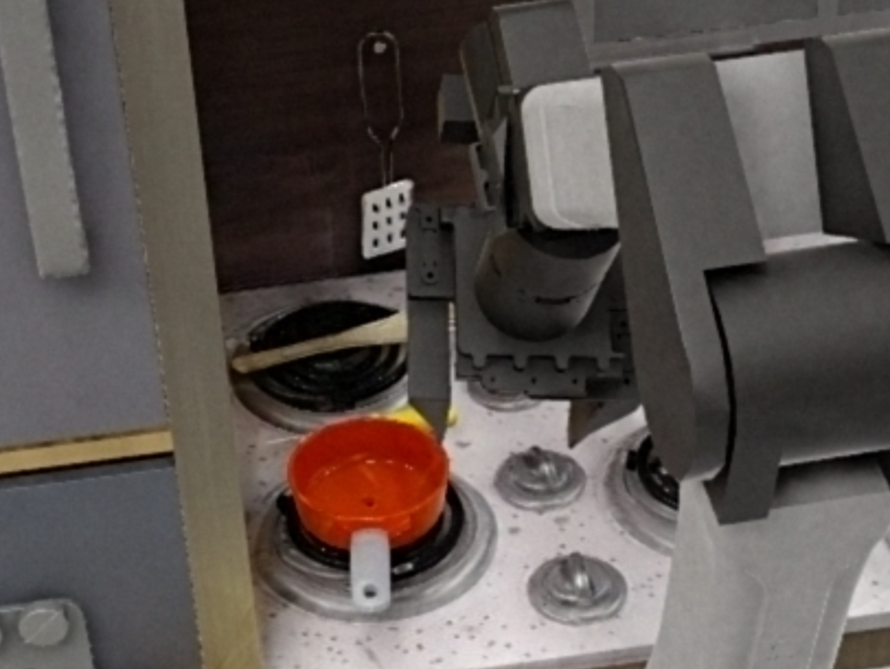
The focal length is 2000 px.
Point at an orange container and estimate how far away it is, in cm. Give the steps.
Pixel: (397, 499)
Edges: (320, 538), (449, 460)
Apparent size = sqrt((449 - 320)^2 + (538 - 460)^2) = 151 px
Real size ≈ 8.4 cm
Distance = focal length * real size / apparent size = 2000 * 8.4 / 151 = 111.3 cm
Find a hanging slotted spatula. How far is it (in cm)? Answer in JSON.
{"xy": [404, 189], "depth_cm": 130.4}
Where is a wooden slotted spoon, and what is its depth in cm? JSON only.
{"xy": [367, 336], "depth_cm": 125.6}
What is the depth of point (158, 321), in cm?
90.0
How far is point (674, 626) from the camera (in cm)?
69.8
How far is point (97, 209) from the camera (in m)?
0.864
